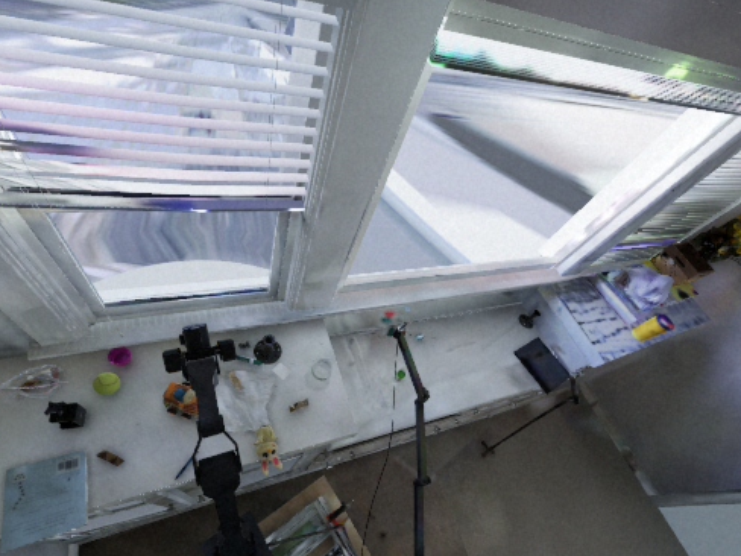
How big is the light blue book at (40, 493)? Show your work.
Actual size ≈ 18.3 cm
Endpoints: (33, 463), (52, 536)
Apparent size = √((52 - 33)² + (536 - 463)²) = 75 px
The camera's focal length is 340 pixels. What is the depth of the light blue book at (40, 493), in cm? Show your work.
Depth = focal length × actual size / apparent size = 340 × 18.3 / 75 = 83.0 cm
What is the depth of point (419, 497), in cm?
97.1
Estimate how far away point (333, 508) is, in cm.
119.7
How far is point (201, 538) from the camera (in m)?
1.742
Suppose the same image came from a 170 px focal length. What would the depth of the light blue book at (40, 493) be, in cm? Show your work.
Depth = focal length × actual size / apparent size = 170 × 18.3 / 75 = 41.5 cm
